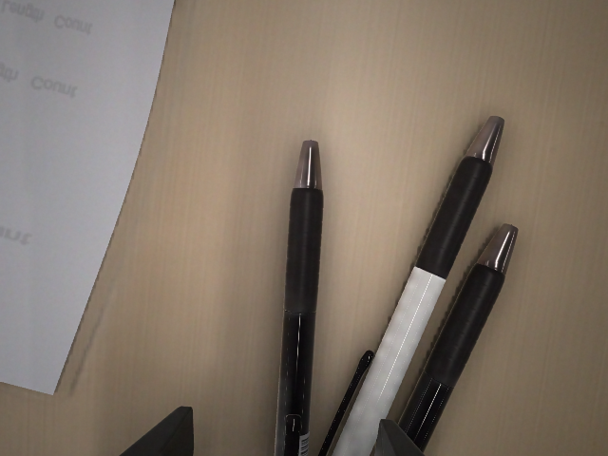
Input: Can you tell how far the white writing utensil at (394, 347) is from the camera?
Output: 14.0 cm
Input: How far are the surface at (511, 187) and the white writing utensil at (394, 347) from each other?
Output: 6.6 cm
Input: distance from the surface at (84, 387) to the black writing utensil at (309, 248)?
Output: 8.8 cm
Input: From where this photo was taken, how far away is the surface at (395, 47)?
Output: 15.0 cm
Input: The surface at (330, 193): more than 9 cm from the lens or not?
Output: yes
